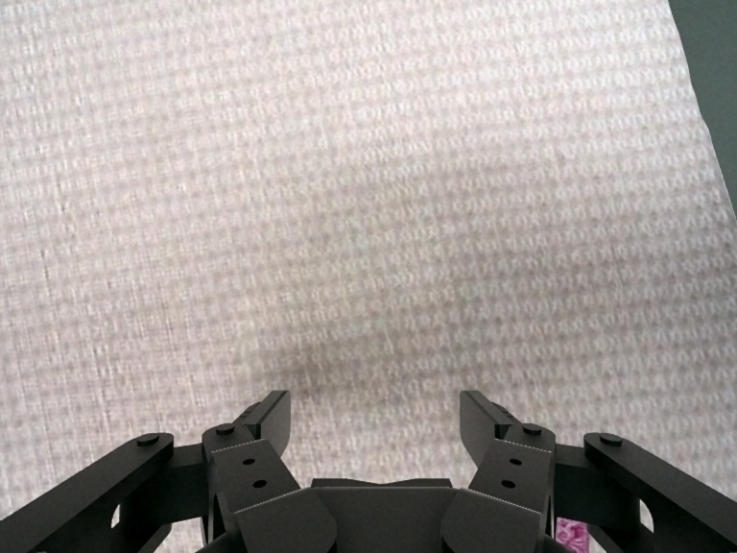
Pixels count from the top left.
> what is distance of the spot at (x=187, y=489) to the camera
8.3 cm
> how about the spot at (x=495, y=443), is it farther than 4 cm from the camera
yes
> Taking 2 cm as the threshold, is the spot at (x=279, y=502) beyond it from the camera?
yes
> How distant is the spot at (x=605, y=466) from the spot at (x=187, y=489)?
10.6 cm
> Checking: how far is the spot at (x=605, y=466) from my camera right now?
7.9 cm
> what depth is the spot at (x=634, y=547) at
7.5 cm
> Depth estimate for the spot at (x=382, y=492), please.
6.6 cm
